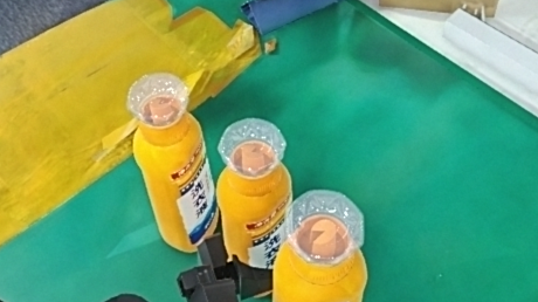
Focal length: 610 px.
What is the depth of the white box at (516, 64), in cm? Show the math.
Real size: about 6.1 cm
Endpoints: (509, 77), (527, 45)
Apparent size = sqrt((527 - 509)^2 + (77 - 45)^2) = 37 px
Distance from the camera = focal length * real size / apparent size = 610 * 6.1 / 37 = 100.6 cm
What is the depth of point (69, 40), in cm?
111.6
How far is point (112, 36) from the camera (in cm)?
111.9
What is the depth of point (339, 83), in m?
1.035
